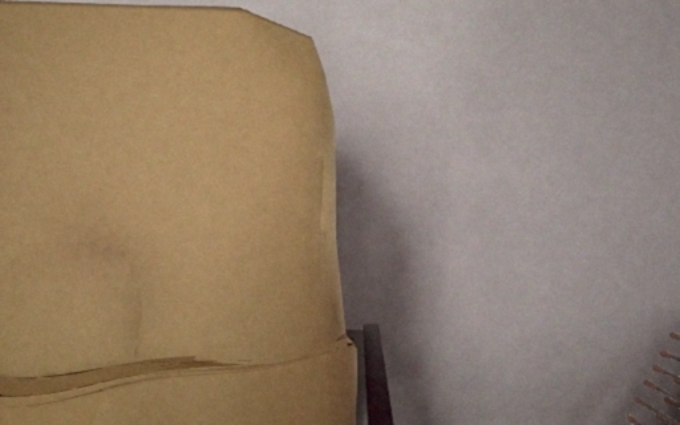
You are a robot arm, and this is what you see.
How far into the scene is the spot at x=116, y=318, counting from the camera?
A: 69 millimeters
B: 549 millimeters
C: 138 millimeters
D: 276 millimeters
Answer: A
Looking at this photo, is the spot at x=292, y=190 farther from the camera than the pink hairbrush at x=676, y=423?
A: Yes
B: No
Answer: B
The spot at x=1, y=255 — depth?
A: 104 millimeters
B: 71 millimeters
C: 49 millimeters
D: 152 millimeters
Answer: B
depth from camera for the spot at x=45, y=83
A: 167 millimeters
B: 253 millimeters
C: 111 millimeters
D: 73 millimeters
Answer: D
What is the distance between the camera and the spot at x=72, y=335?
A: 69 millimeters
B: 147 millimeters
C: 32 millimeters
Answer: A
